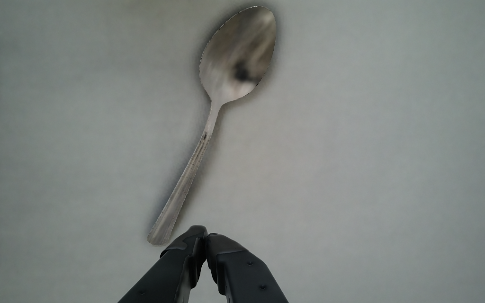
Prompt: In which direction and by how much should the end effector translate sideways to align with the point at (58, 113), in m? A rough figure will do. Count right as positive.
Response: -0.09

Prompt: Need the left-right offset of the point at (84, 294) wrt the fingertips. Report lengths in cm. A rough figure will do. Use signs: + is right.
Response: -10

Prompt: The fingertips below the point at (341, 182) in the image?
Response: yes

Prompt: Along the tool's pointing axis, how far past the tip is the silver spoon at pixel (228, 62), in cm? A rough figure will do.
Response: 7

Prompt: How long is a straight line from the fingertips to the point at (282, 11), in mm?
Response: 108

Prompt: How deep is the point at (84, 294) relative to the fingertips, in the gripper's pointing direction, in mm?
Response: 59

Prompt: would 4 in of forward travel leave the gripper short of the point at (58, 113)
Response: no

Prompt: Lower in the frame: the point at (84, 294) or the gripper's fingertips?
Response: the point at (84, 294)

